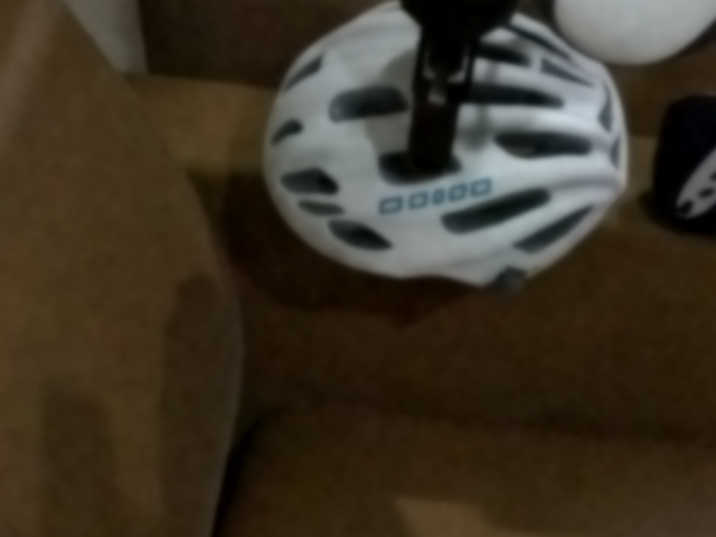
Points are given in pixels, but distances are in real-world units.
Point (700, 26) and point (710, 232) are 45 centimeters apart.
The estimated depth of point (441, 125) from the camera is 89 centimeters.
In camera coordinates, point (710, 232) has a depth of 112 centimeters.
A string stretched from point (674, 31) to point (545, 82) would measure 31 centimeters.
